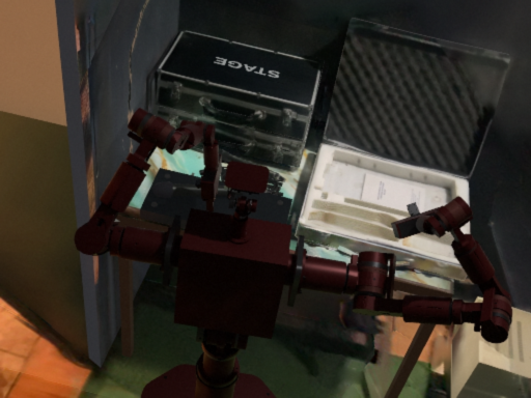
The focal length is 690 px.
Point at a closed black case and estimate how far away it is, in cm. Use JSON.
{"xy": [274, 95], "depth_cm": 249.7}
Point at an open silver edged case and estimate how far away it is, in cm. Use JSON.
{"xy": [451, 85], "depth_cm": 254.9}
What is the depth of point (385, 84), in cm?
258.7
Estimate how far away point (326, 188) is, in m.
2.622
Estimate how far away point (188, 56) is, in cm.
260.4
